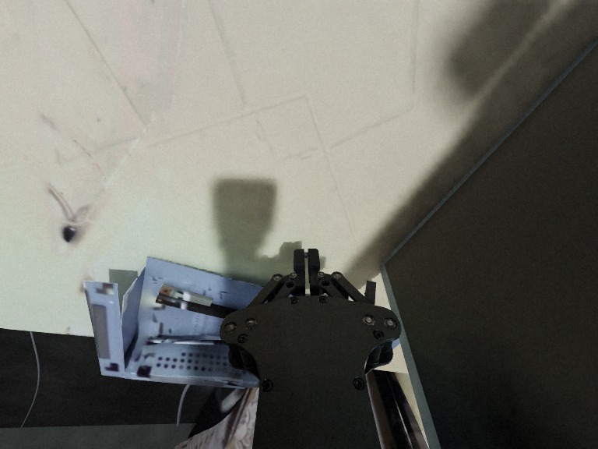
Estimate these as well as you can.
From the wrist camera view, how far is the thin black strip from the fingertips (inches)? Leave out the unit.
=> 5
